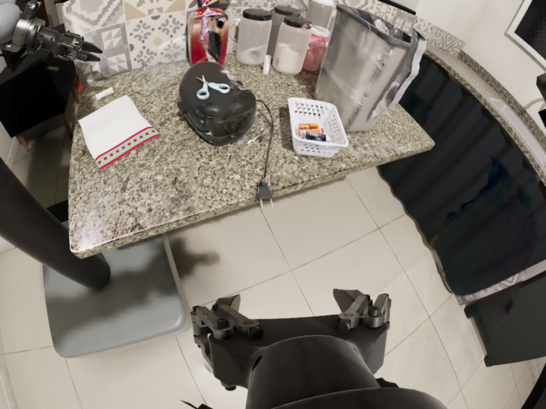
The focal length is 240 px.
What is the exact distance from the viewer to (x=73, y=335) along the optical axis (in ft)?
1.894

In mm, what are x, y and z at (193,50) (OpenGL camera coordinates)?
(-225, 433, -567)

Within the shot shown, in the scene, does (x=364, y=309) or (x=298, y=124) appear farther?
(x=298, y=124)

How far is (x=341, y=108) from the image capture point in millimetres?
530

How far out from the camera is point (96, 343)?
59.0 cm

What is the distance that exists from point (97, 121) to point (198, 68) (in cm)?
28.1

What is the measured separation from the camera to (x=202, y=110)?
1.404ft

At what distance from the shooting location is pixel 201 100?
442 mm

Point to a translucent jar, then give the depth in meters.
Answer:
[288,51], 0.616 meters

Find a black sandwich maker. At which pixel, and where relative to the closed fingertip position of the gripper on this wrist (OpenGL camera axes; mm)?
[226, 120], offset (-99, 241, -203)

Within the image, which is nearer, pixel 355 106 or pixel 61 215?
pixel 355 106

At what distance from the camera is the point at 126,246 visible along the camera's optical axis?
79.8cm

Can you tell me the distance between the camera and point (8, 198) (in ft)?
0.871

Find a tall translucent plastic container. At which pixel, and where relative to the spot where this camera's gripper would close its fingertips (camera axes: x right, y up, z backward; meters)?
(353,78), offset (0.161, 0.359, -0.235)

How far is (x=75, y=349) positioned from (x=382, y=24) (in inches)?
51.04

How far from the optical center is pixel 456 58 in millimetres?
1114

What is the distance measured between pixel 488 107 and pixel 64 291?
1.957 m

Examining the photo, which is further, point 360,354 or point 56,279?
point 56,279

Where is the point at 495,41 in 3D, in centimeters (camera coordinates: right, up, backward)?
(146.4, 107.1, -85.1)

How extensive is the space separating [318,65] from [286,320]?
803mm

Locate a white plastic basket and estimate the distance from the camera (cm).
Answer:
(297, 146), 47.5 cm
